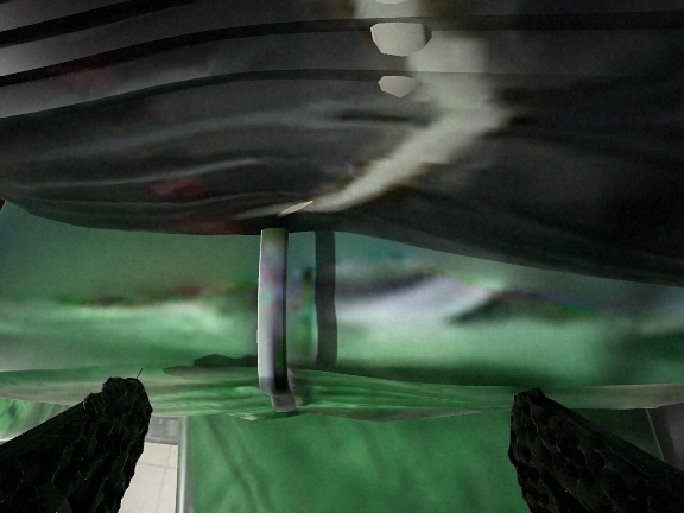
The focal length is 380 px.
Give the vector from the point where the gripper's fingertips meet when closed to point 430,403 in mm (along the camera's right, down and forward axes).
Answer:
(33, 12, 32)

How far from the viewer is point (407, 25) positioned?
1.80 inches

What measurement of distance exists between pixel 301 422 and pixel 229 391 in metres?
0.06

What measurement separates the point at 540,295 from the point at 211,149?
0.241 feet

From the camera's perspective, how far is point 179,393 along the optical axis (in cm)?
11.6

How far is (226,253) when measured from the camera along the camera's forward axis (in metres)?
0.10

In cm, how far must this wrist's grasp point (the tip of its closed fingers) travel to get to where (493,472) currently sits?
10.0

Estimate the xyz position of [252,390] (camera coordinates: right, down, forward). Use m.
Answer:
(-0.029, 0.042, 0.117)

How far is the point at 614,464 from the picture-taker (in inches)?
2.54

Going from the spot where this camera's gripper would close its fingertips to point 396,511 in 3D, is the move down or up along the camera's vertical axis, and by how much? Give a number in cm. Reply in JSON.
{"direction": "down", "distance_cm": 6.5}

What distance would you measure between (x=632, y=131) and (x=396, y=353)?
59mm

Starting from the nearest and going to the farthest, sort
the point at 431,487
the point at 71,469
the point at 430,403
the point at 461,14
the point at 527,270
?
1. the point at 461,14
2. the point at 71,469
3. the point at 527,270
4. the point at 430,403
5. the point at 431,487

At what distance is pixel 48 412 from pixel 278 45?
22.2cm

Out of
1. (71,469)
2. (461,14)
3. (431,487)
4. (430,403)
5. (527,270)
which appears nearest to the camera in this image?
(461,14)

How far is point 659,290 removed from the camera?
83 millimetres

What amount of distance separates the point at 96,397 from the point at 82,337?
2.8cm

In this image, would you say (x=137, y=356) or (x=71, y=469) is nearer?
(x=71, y=469)

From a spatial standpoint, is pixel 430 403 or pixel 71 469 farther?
pixel 430 403

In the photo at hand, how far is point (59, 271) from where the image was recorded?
3.89 inches

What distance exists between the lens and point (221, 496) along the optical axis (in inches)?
6.29

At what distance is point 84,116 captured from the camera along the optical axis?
0.200 ft

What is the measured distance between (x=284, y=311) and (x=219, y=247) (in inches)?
1.19

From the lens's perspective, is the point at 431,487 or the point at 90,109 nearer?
the point at 90,109

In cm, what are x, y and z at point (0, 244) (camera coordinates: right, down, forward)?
(-10.0, -0.4, 10.2)

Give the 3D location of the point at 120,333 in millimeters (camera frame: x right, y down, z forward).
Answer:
(-58, 20, 94)

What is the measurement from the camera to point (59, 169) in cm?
7.1

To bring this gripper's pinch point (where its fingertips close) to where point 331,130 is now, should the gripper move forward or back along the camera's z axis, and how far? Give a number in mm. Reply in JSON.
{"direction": "back", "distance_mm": 35}
